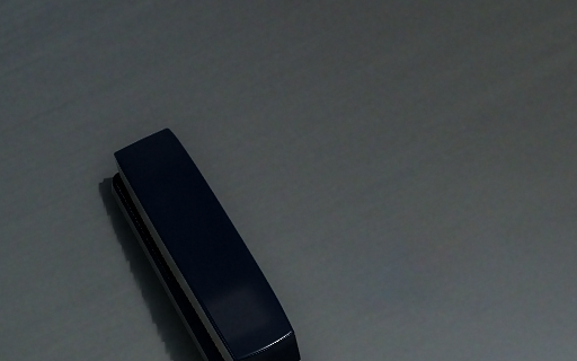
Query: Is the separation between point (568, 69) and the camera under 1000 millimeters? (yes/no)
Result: Yes
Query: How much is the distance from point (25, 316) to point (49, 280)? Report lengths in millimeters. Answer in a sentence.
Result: It's about 18 millimeters.
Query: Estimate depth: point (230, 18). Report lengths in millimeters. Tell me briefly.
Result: Depth: 862 millimeters.
